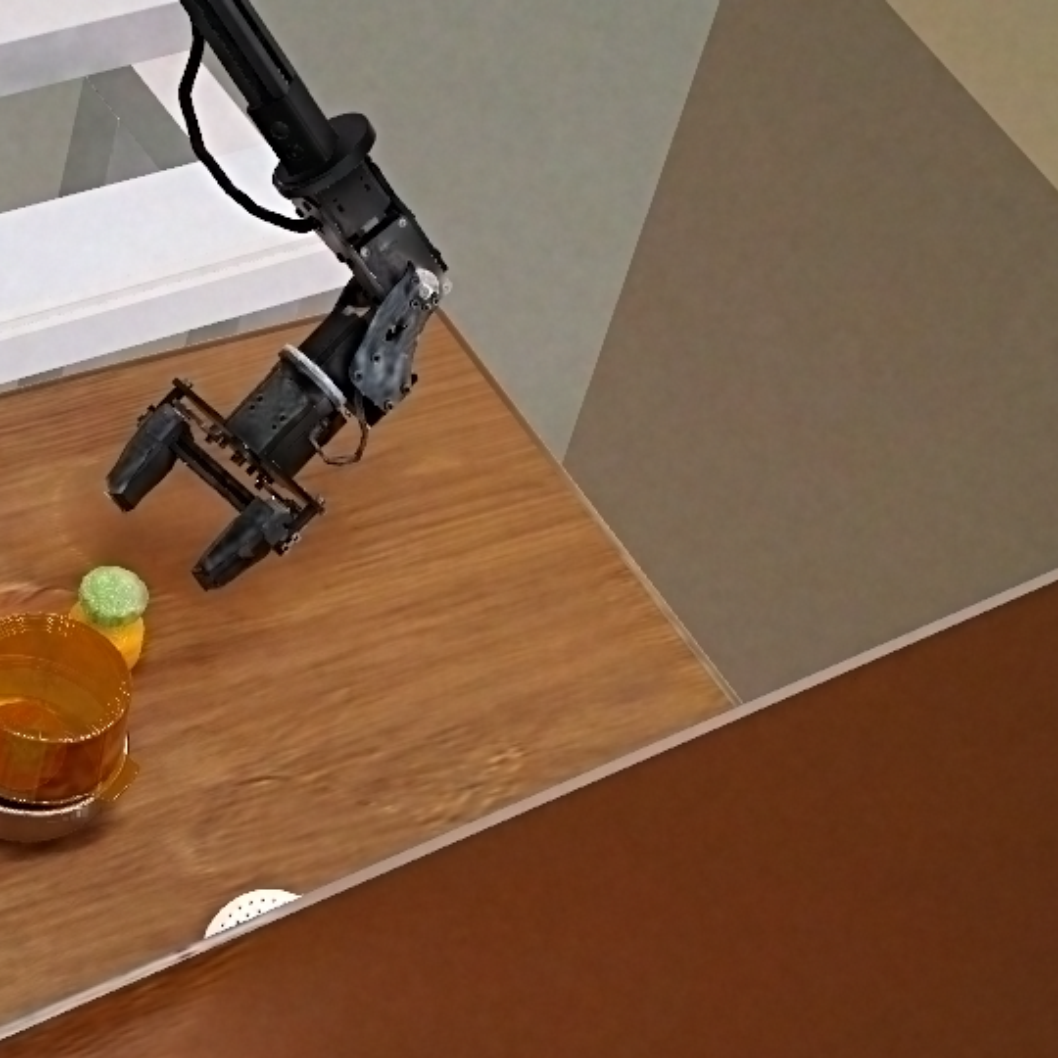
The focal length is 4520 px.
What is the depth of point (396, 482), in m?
2.26
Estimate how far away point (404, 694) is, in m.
2.16
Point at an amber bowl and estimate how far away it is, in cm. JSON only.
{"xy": [67, 727], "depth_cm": 200.4}
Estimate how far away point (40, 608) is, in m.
2.15
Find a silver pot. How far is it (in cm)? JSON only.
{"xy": [6, 814], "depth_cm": 202.5}
